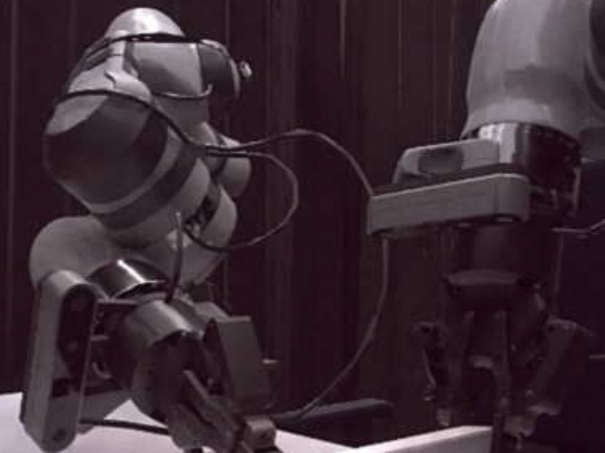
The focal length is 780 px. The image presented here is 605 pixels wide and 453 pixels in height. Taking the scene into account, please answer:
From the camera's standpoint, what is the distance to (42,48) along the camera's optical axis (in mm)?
2000

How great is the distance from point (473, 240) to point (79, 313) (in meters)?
0.27

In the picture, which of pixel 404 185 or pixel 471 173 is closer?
pixel 471 173

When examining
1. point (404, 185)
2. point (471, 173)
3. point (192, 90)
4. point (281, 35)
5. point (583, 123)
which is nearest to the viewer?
point (471, 173)

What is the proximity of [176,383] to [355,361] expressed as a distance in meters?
0.13

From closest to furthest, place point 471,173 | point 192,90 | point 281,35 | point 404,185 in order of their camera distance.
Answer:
point 471,173
point 404,185
point 192,90
point 281,35

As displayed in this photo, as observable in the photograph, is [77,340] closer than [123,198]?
Yes

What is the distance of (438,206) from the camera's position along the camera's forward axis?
50.0 centimetres

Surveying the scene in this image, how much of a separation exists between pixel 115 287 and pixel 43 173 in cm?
153.5

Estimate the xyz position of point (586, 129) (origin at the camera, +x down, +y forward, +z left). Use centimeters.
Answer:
(-6.9, 56.2, -20.2)

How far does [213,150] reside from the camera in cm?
65.6

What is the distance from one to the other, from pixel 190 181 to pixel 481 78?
23.5cm

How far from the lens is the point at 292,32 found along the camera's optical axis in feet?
7.21

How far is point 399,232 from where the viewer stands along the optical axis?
1.756 feet

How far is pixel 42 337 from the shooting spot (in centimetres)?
48.7

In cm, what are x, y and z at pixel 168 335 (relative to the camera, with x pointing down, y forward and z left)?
(7.4, 52.0, 9.1)

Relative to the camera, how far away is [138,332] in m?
0.52

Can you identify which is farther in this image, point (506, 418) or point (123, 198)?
point (123, 198)

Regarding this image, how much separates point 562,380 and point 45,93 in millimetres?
1771

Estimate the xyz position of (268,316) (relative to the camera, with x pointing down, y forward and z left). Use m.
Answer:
(0.253, 2.163, 0.094)

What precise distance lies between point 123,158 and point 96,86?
6.7 cm

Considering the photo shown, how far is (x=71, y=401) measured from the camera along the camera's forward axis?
0.50 metres

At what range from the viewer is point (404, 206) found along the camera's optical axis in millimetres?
521
